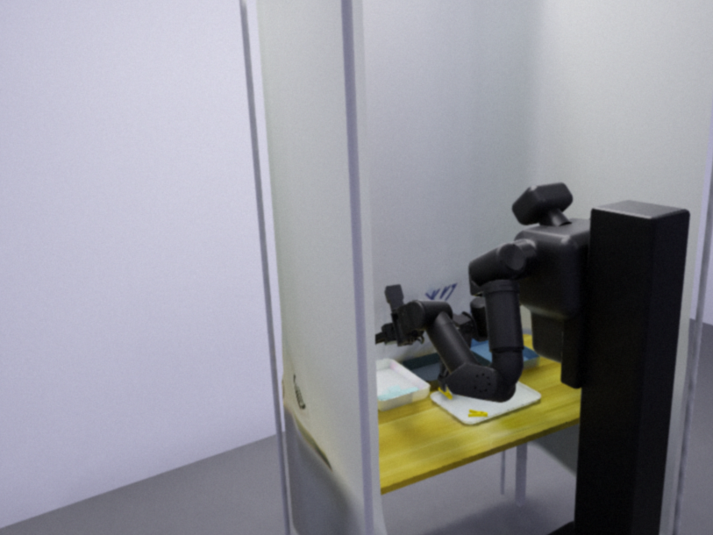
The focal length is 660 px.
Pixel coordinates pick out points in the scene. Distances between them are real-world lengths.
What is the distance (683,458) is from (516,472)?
31.17 inches

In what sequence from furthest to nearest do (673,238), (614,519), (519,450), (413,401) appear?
(519,450) > (413,401) > (614,519) > (673,238)

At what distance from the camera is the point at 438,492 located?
283.9 centimetres

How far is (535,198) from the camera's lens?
5.646 feet

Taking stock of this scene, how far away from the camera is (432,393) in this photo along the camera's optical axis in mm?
2109

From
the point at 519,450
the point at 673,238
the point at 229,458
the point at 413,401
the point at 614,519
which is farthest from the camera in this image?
the point at 229,458

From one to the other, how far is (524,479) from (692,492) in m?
0.742

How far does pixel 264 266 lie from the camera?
204.5 cm

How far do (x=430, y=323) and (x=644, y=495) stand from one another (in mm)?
700

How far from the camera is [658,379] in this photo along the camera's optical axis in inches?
61.52

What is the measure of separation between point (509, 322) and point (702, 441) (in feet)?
6.970

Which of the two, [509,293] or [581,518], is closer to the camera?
[509,293]

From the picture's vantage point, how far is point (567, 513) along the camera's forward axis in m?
2.653

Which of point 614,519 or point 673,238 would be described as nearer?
point 673,238

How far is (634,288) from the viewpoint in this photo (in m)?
1.491

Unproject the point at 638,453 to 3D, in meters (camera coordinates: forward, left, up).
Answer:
(1.589, -0.694, -0.458)

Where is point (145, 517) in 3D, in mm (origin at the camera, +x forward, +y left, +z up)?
(2795, 874, -1039)

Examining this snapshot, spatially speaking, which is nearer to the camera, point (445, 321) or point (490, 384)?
point (490, 384)

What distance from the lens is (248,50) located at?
6.136ft

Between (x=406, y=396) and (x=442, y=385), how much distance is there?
4.65 inches

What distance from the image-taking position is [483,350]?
2440 mm

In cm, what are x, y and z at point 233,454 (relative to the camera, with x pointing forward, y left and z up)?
(322.0, 58.8, -90.2)

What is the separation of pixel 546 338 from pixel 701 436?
75.87 inches
